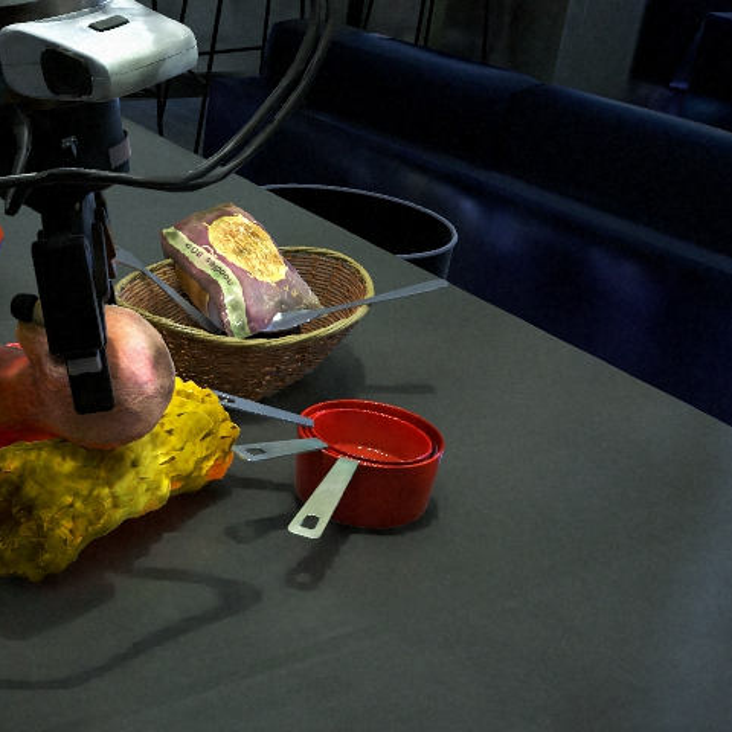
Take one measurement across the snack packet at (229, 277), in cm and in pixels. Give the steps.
True size ≈ 8.1 cm
Endpoints: (195, 304), (275, 243)
Apparent size = √((275 − 195)² + (304 − 243)²) = 101 px
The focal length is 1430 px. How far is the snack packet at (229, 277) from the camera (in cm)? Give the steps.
Depth = focal length × true size / apparent size = 1430 × 8.1 / 101 = 114.7 cm
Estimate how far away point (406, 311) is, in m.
1.242
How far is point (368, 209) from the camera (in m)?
2.368
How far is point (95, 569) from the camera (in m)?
0.810
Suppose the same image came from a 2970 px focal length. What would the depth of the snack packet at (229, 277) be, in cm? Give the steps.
Depth = focal length × true size / apparent size = 2970 × 8.1 / 101 = 238.2 cm
